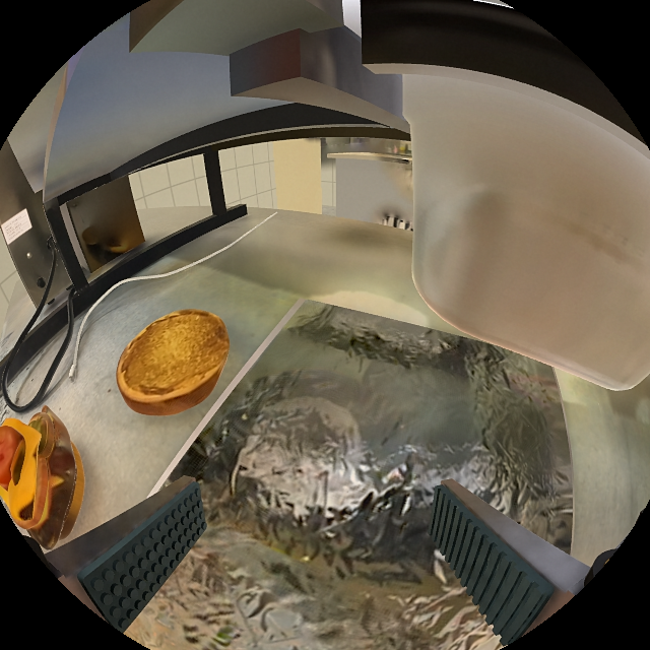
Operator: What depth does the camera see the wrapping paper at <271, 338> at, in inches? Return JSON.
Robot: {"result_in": 9.7}
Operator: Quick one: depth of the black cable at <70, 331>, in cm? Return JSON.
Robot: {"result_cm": 22.7}
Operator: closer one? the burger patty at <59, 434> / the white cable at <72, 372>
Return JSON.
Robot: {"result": "burger patty"}
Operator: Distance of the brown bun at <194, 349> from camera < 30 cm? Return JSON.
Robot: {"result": true}
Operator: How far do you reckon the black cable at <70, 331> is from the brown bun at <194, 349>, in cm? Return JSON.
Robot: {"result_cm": 23.6}
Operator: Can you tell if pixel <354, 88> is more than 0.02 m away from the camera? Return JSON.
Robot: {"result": true}
